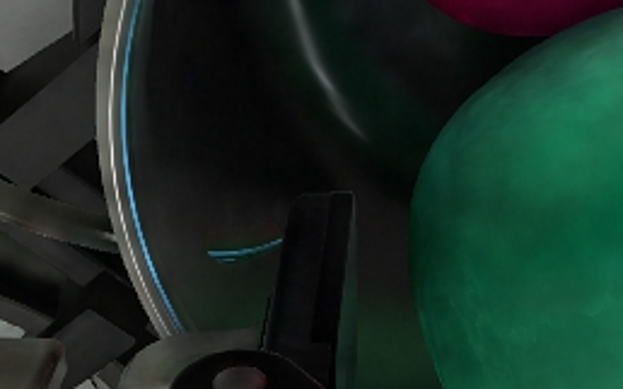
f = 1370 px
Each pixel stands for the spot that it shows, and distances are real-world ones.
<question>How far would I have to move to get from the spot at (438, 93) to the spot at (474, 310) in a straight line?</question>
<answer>The distance is about 6.5 centimeters.</answer>
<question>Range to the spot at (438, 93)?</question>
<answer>It's about 20.4 centimeters away.</answer>
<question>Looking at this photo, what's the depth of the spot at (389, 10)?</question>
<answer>About 19.5 centimeters from the camera.</answer>
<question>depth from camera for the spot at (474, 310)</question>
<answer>14.5 centimeters or so.</answer>
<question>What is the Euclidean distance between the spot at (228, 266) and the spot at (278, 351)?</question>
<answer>About 4.3 centimeters apart.</answer>
